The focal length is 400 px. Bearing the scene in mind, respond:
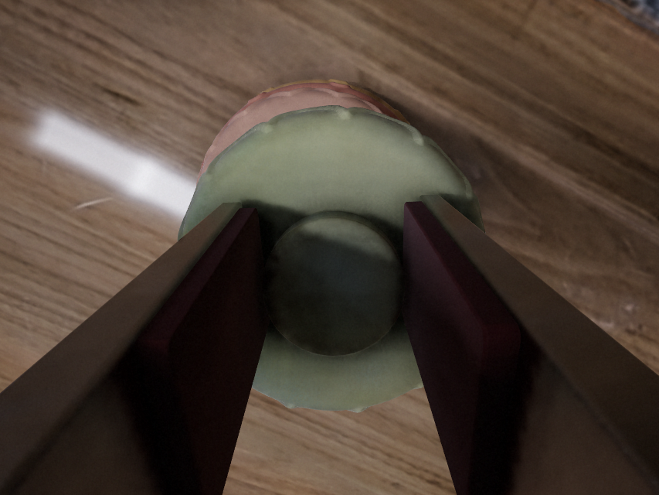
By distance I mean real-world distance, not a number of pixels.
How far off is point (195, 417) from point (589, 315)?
0.649 feet

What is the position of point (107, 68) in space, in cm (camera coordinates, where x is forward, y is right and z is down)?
(16.7, -9.0, -7.3)

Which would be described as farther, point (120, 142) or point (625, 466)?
point (120, 142)

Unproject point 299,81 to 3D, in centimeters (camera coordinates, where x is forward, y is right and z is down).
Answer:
(15.2, -1.1, -6.3)

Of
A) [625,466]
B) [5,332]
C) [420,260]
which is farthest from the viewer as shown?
[5,332]

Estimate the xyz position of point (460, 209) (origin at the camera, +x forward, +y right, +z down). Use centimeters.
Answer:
(7.6, 2.6, -0.7)

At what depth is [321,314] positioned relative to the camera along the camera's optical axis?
7.1 cm

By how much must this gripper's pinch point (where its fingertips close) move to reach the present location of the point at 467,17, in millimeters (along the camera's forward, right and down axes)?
(83, 55, -96)

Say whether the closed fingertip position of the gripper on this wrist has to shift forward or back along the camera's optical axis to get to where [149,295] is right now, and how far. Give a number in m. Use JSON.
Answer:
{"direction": "back", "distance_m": 0.036}

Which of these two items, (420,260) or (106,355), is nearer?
(106,355)

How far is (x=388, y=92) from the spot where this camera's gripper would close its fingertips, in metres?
0.12

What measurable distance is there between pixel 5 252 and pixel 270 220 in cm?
17.0

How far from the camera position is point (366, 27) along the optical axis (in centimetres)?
16.1

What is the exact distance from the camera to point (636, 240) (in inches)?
6.88

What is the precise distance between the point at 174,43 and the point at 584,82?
170mm

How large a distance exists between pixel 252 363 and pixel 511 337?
42 mm

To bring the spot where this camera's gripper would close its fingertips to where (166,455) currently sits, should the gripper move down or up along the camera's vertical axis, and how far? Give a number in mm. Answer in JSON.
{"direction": "down", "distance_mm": 16}

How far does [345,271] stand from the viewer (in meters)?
0.07

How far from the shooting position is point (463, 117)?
0.546ft

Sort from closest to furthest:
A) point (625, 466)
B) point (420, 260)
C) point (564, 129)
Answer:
point (625, 466) → point (420, 260) → point (564, 129)

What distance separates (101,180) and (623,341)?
25.0 cm

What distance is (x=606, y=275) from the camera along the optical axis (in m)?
0.18

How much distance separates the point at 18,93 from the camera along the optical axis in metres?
0.17

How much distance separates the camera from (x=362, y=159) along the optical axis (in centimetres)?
7.5

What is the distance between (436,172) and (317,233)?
2.6 centimetres

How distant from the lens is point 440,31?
0.16 meters

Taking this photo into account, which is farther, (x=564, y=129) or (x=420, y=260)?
(x=564, y=129)
